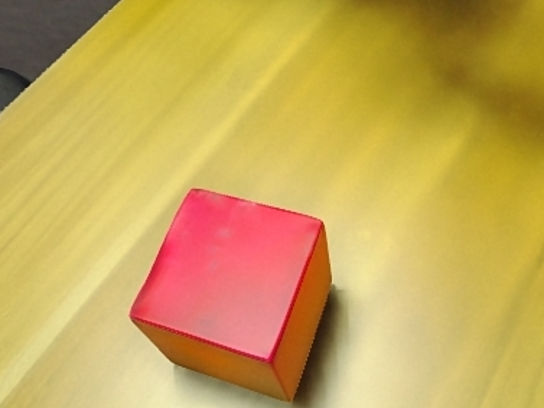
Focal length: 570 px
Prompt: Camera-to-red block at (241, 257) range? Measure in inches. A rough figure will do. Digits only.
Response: 6

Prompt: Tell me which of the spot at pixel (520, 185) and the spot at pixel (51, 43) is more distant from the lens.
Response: spot at pixel (51, 43)

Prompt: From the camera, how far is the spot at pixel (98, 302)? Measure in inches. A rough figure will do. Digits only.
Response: 7

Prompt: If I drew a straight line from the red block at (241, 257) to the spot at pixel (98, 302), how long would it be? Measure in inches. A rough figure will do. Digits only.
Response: 3

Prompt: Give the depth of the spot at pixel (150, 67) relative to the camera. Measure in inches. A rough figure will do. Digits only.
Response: 10

